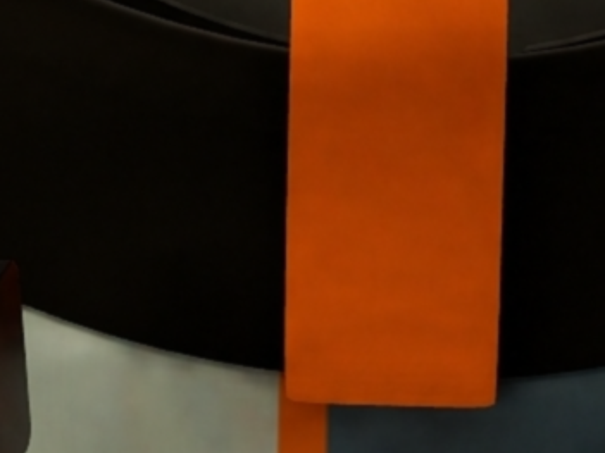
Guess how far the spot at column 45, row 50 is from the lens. Around 19.0 cm.
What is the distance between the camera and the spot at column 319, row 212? I'd estimate 17.5 cm.
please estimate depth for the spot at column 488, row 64 About 17.2 cm.
